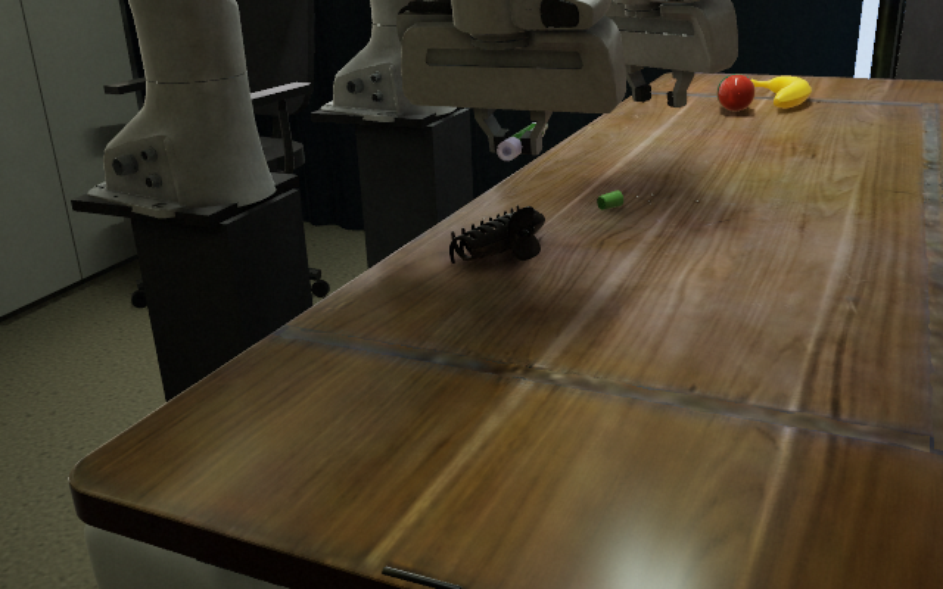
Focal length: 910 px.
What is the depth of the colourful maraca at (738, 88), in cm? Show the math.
Physical size ≈ 5.5 cm
Edges: (722, 105), (749, 78)
Size in pixels = sqrt((749 - 722)^2 + (105 - 78)^2) = 38 px
Distance = focal length * physical size / size in pixels = 910 * 5.5 / 38 = 131.7 cm
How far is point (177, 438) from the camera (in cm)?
58.5
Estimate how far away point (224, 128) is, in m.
1.01
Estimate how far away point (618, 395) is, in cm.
61.3
